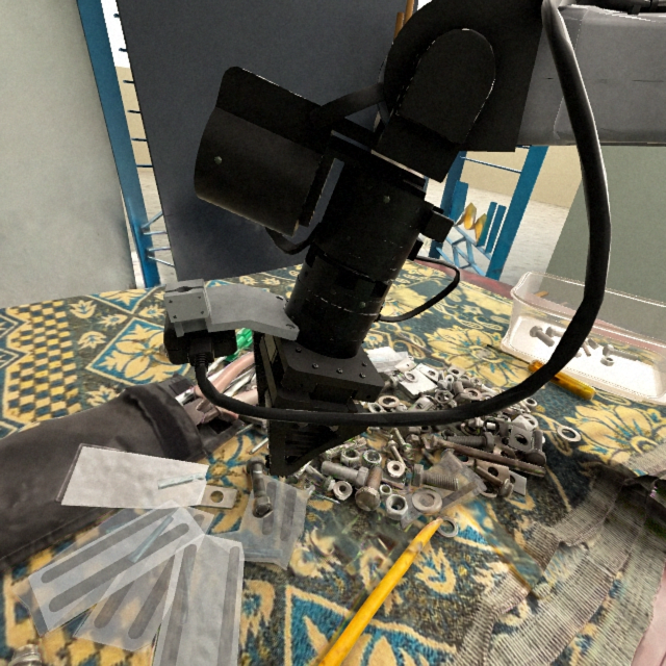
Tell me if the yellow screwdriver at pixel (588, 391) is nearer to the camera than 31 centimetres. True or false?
False
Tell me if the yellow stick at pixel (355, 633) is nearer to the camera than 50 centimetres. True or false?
True
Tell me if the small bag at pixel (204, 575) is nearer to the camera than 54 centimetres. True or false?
True
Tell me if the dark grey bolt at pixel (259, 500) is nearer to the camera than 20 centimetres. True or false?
False
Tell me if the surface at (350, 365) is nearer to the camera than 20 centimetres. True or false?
False
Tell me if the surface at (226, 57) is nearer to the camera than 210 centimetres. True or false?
True
